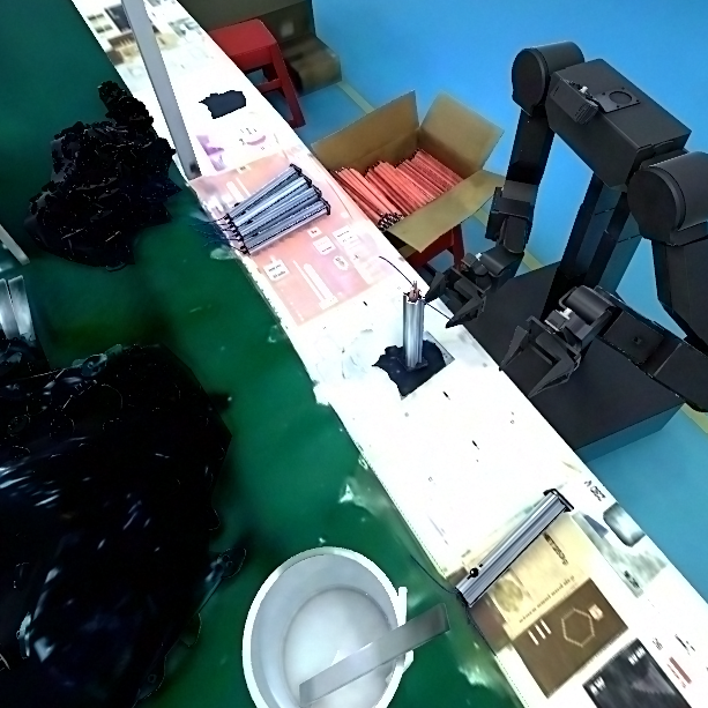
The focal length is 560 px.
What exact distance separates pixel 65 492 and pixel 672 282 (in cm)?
110.7

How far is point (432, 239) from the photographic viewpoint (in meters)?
1.455

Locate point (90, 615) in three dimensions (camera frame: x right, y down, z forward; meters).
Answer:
(-0.402, 0.379, 0.970)

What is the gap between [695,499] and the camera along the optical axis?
5.846ft

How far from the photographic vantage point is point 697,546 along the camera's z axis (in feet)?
5.648

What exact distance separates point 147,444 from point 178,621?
30.4cm

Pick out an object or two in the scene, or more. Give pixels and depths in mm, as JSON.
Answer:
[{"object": "cardboard box", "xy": [461, 154], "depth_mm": 1637}]

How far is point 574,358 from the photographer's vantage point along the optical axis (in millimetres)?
888

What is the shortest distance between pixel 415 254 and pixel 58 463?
1.085m

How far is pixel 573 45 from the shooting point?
103.6cm

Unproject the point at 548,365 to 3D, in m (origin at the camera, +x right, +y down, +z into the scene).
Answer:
(0.619, 0.001, 1.753)

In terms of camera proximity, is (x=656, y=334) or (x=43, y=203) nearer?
(x=656, y=334)

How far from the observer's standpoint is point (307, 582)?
97.1cm

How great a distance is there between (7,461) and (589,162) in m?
1.234

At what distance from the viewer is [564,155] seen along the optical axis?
2.569m

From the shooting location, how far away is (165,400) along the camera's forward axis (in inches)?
47.88
